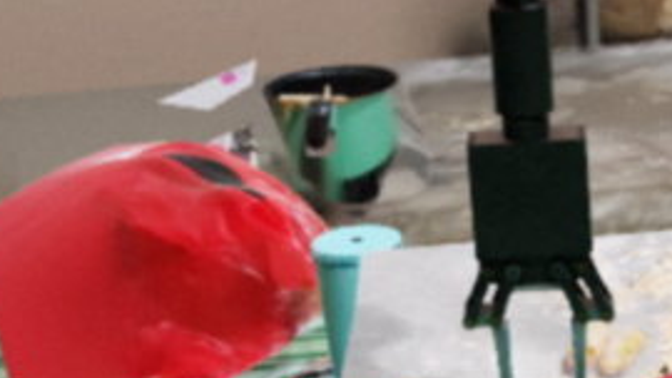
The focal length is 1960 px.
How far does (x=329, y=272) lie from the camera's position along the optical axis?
2345 mm

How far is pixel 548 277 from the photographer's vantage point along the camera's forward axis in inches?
60.76

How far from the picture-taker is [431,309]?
194.2 cm

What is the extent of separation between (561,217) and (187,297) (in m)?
0.970

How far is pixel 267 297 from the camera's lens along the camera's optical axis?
246.2 centimetres

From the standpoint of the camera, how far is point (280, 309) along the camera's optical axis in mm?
2472

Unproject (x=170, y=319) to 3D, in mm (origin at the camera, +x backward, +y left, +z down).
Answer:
(-2421, 201, 159)

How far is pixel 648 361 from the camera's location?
1.764 m

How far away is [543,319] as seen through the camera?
188.6cm

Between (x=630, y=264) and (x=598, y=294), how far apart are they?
47.3cm

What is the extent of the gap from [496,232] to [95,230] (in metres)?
1.049

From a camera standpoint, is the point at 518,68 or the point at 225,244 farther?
the point at 225,244

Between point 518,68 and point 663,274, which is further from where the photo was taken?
point 663,274

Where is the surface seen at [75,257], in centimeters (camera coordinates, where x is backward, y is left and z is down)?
(-248.5, 32.2, 8.5)

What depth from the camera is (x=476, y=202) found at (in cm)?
152.3

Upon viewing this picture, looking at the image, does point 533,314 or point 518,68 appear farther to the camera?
point 533,314

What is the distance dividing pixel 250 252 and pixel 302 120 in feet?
1.367
